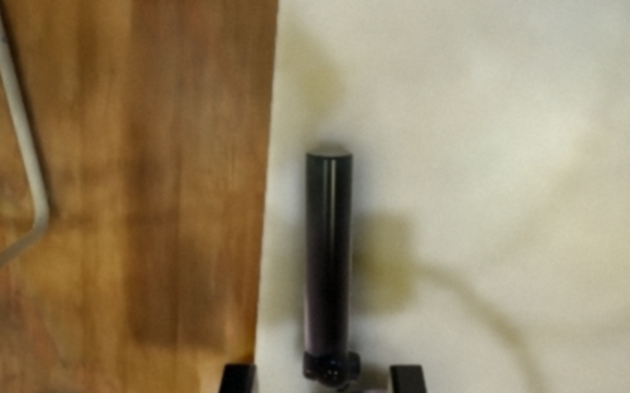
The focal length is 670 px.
The nearer to the camera, of the furniture at (x=39, y=224) and the surface at (x=422, y=251), is the surface at (x=422, y=251).
Measured from the camera, the farther of the surface at (x=222, y=313) and the surface at (x=597, y=310) is the surface at (x=222, y=313).
As the crow flies, the furniture at (x=39, y=224) to the surface at (x=422, y=251) is 85 cm.
